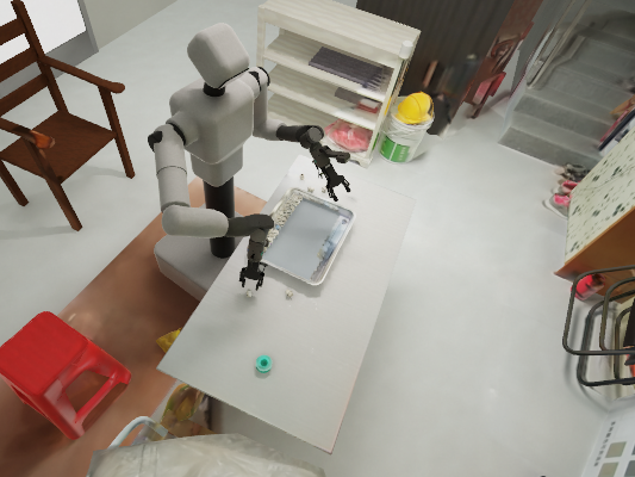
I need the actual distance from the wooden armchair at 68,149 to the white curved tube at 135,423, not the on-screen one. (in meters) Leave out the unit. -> 1.56
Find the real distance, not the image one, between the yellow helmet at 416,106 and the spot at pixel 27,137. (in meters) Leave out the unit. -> 2.25
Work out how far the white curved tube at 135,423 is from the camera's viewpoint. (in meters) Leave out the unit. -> 1.41
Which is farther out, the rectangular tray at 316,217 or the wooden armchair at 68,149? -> wooden armchair
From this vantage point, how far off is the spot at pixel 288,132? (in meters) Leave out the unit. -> 1.63
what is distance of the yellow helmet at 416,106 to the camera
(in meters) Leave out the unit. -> 2.77
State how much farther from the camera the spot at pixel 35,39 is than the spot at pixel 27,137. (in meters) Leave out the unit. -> 0.26
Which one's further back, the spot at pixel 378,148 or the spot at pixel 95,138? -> spot at pixel 378,148
